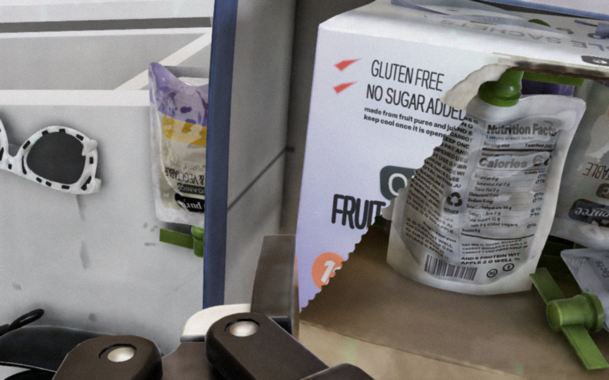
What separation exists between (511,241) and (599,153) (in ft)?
0.194

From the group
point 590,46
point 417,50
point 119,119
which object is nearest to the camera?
point 417,50

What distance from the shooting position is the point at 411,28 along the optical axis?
28.6 cm

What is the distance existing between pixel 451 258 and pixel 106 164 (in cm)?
26.0

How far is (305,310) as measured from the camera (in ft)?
1.114

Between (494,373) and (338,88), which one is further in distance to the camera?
(494,373)

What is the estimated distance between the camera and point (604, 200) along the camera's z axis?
36.0 centimetres

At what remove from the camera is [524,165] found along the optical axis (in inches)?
12.86

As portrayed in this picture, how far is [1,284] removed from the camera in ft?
1.927

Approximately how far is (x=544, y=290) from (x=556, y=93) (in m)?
0.096

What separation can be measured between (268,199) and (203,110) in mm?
66

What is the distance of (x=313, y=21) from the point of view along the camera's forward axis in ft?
1.354

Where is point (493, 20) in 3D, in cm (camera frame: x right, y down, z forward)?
(8.9, -8.0, 34.2)

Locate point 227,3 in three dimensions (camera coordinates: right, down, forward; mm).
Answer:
(-34, -82, 319)

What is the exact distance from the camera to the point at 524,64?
0.839 ft

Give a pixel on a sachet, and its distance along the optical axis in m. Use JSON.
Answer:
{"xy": [561, 310], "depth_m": 0.336}

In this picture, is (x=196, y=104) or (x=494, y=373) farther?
(x=196, y=104)

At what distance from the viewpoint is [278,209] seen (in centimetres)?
45.7
